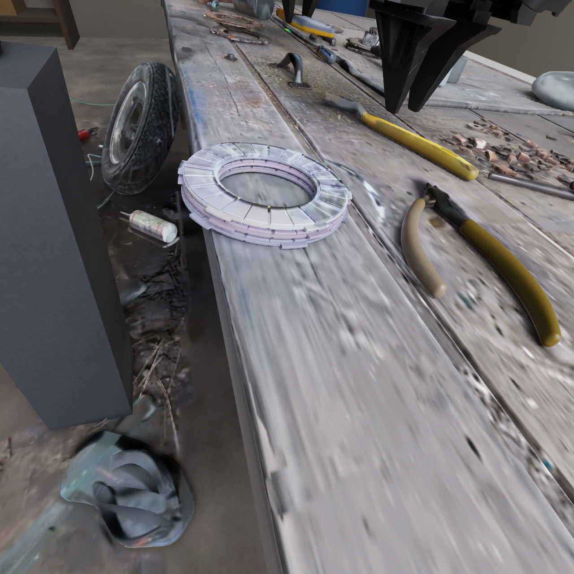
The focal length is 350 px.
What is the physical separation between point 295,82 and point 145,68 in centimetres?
86.7

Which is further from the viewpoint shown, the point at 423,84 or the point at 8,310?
the point at 8,310

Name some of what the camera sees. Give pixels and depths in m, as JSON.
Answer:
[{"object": "grey clutch plate", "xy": [263, 41], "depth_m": 0.541}, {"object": "black tire", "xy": [149, 136], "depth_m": 0.974}, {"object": "white cylindrical container", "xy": [137, 217], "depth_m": 1.022}, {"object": "pliers", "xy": [411, 244], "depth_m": 0.182}]

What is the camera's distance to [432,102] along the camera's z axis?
0.43m

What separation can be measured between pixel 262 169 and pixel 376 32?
541 mm

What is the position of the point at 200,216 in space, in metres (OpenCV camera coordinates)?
(-0.044, -0.036, 0.175)

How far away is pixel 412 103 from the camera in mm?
312

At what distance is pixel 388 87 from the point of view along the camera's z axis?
11.27 inches

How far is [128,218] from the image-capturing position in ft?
3.49

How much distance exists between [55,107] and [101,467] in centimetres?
55.1

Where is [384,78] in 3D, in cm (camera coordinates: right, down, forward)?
(8.0, -17.2, 28.5)

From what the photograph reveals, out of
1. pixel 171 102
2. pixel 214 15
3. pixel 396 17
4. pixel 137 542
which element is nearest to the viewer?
pixel 396 17

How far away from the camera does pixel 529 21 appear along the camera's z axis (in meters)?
0.28

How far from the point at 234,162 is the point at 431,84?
19.9 cm

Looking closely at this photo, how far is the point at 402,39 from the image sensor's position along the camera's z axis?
0.852 ft

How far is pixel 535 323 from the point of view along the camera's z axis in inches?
6.39

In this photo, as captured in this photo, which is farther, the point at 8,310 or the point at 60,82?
the point at 8,310

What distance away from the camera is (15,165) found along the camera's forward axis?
0.31 meters
